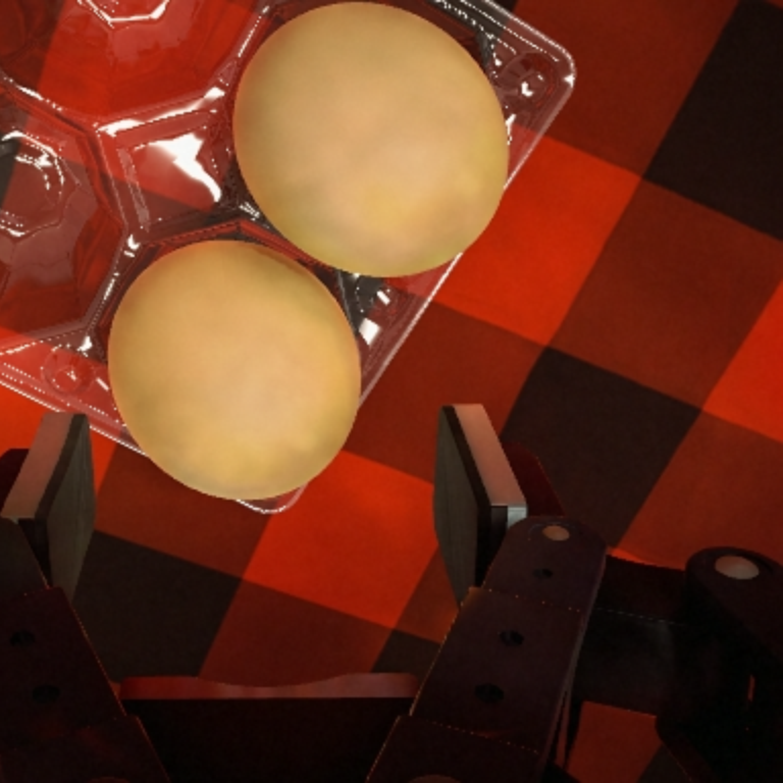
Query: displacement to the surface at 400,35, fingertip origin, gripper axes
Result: Shift 2.1 cm to the right, 6.3 cm up and 1.5 cm forward.
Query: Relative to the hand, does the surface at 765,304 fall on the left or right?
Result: I'm going with right.
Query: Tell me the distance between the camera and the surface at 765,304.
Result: The depth is 24.8 cm.
